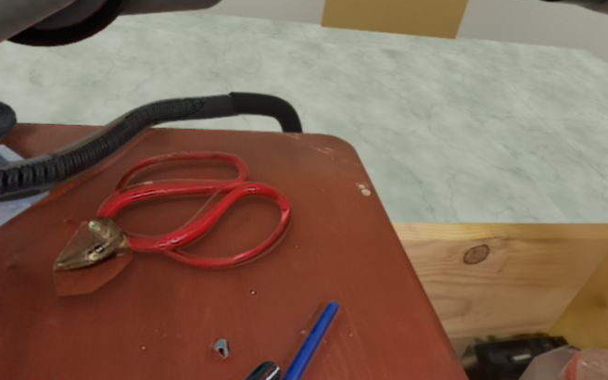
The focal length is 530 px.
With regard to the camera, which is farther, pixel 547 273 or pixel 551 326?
pixel 551 326

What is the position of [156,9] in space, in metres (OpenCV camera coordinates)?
(-0.053, -0.064, 0.190)

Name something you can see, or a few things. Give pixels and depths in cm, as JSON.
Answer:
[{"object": "hose", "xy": [5, 185], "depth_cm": 30.9}]

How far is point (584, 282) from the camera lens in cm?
50.6

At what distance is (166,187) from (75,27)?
0.614 ft

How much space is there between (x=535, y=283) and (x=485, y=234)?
0.093 metres

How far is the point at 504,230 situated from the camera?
1.484 feet

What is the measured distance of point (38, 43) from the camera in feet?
0.541

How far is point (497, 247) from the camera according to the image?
1.466 ft

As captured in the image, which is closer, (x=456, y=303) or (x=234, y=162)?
(x=234, y=162)

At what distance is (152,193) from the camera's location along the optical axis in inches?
13.49

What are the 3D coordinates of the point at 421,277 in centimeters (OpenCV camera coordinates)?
(10.0, 7.5, 45.4)

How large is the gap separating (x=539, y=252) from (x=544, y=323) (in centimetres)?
12.0

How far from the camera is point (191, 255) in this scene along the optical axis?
1.004 ft

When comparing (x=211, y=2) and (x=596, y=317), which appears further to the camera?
(x=596, y=317)

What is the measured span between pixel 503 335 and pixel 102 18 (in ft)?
1.642

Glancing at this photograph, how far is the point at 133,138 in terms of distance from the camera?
391 mm

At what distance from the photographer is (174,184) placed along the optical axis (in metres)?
0.349
